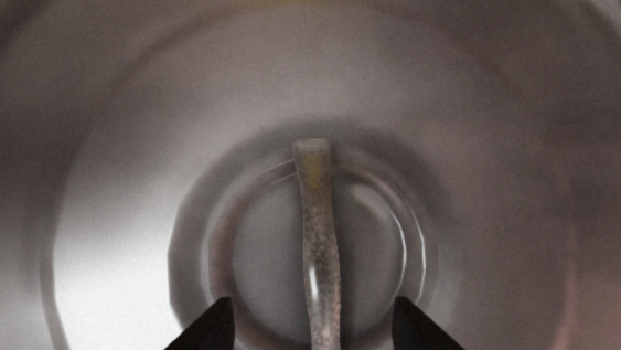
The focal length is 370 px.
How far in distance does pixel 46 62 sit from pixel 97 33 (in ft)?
0.085

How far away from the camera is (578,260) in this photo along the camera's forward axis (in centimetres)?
17.8

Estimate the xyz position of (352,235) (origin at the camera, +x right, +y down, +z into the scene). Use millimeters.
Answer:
(21, 30, 183)

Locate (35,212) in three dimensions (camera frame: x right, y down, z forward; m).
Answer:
(-0.123, 0.017, 0.166)

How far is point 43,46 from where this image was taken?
166mm

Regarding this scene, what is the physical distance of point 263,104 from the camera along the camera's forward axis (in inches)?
6.57

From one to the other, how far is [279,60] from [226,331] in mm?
116

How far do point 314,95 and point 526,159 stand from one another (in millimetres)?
104

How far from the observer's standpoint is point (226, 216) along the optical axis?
17.3 centimetres

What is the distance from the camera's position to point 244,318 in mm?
179

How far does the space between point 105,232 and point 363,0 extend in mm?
156

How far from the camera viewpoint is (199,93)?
166mm

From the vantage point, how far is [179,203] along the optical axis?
6.54 inches

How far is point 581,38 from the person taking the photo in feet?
0.582

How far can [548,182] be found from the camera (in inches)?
6.87

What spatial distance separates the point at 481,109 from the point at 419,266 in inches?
3.11

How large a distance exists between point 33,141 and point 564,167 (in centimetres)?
24.5

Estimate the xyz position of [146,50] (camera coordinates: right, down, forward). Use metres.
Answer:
(-0.073, -0.056, 0.166)
